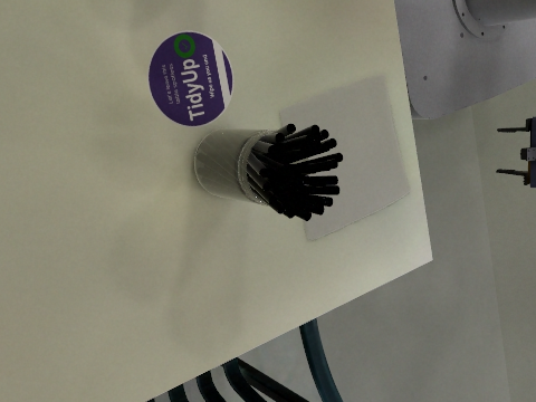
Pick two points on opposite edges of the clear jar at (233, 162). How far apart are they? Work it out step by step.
True span ≈ 9.0 cm
Edge pixels: (229, 198), (237, 128)
Apparent span = sqrt((237 - 229)^2 + (198 - 128)^2) = 70 px
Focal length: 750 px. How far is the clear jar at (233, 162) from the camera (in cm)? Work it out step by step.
Distance from the camera = focal length * true span / apparent span = 750 * 9.0 / 70 = 96.4 cm
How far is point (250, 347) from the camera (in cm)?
108.2
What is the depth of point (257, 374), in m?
1.53
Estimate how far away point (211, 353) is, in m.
1.04
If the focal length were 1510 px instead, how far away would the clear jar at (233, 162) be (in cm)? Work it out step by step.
Distance from the camera = focal length * true span / apparent span = 1510 * 9.0 / 70 = 194.1 cm
